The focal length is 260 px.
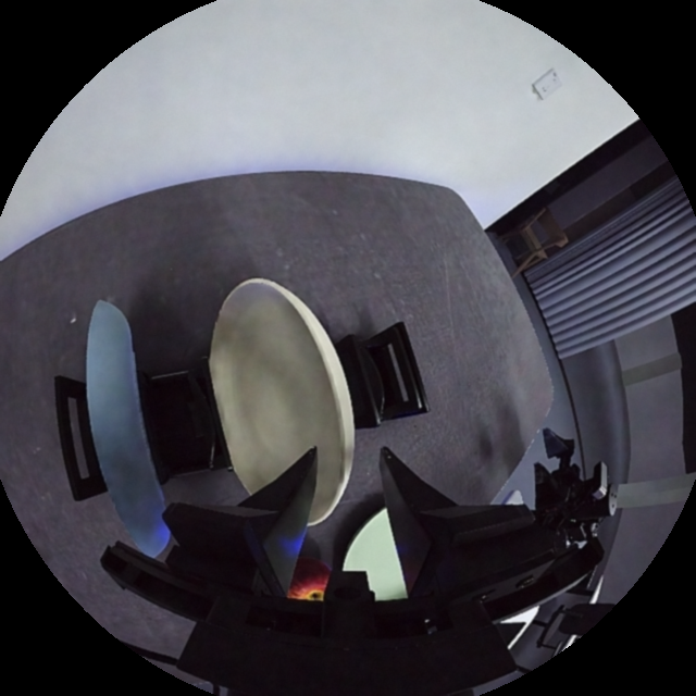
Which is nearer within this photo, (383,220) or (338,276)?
(338,276)

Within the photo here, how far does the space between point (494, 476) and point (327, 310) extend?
17.93 inches

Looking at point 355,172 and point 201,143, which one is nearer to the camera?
point 201,143

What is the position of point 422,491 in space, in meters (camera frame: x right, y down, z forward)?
(0.028, 0.053, 0.082)

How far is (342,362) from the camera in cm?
33.4

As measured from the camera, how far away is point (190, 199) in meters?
0.308

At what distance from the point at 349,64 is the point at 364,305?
403mm

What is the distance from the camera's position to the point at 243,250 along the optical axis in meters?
0.326

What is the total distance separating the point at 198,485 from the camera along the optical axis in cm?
22.4

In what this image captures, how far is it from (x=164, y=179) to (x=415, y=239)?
19.76 inches

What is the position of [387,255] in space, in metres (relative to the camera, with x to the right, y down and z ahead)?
(0.073, -0.170, 0.444)

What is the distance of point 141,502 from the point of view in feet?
0.262

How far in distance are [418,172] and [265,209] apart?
0.459 metres

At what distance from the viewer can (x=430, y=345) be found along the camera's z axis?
42.4 cm

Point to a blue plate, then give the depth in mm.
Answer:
(145, 513), 80 mm

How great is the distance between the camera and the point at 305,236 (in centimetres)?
37.8

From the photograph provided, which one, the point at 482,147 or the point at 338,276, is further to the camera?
the point at 482,147

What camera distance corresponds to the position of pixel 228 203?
33.6cm
